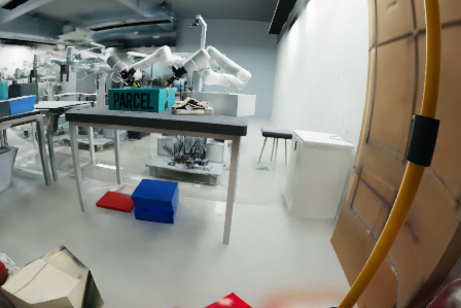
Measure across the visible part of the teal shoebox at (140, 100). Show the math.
Real size ~ 15.3 cm
Endpoints: (140, 111), (141, 87)
Apparent size = sqrt((141 - 140)**2 + (111 - 87)**2) = 24 px
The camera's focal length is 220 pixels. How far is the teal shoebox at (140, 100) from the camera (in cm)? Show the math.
Depth = focal length * real size / apparent size = 220 * 15.3 / 24 = 140.2 cm
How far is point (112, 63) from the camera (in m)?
1.559
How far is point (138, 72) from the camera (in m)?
2.069
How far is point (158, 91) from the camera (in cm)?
131.5
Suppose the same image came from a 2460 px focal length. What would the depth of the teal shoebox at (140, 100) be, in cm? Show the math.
Depth = focal length * real size / apparent size = 2460 * 15.3 / 24 = 1568.2 cm
